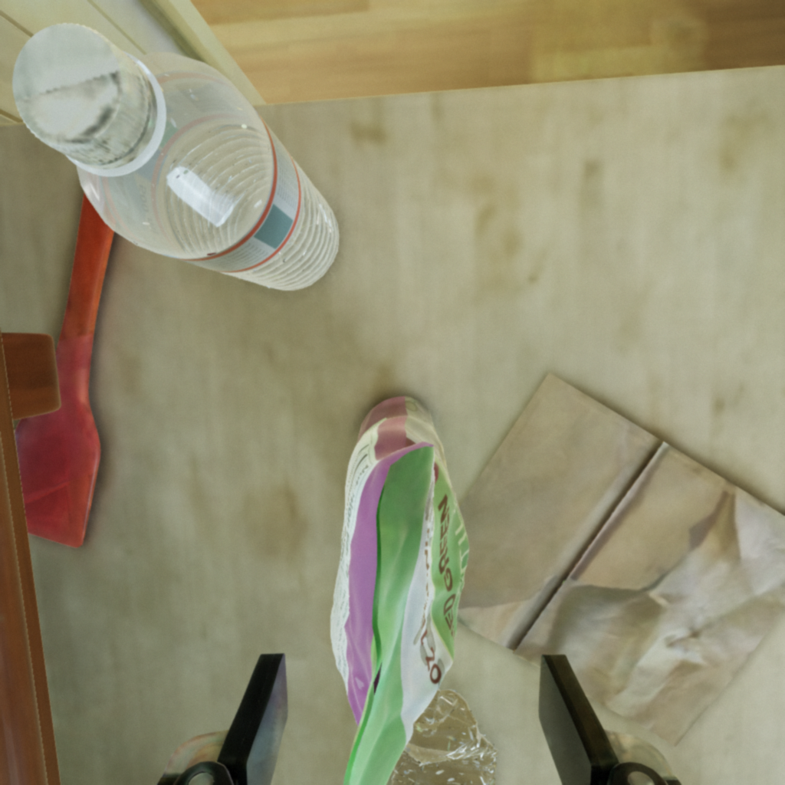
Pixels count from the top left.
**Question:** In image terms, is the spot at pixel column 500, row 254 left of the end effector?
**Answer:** No

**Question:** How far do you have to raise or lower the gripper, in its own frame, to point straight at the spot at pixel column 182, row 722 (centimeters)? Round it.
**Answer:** The gripper's vertical error to the spot at pixel column 182, row 722, expressed in its own frame, is 18 centimeters down.

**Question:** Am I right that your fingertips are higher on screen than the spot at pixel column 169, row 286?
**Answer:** No.

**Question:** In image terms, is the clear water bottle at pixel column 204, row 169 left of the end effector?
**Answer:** Yes

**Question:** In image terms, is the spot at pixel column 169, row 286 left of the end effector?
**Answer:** Yes

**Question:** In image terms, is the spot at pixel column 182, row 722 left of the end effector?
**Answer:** Yes

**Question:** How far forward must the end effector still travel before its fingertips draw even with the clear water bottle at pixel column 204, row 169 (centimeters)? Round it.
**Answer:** In the gripper's forward direction, the gap from the tips to the clear water bottle at pixel column 204, row 169 measures 2 centimeters.

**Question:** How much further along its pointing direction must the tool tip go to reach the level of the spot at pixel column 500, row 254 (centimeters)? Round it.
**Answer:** Projected onto the approach axis, the distance from the fingertips to the spot at pixel column 500, row 254 comes to 17 centimeters.

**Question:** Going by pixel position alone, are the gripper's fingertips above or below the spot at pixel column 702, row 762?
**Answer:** The gripper's fingertips appear above the spot at pixel column 702, row 762 in the picture.

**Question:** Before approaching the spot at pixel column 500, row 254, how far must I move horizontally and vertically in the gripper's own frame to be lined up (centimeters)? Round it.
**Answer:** The alignment correction needed for the spot at pixel column 500, row 254 in the gripper's frame is 6 centimeters to the right and 14 centimeters up.

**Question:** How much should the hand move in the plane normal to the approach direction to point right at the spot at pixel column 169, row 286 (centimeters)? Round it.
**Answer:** To line the gripper up with the spot at pixel column 169, row 286 in its own frame, it should move 15 centimeters to the left and 12 centimeters up.

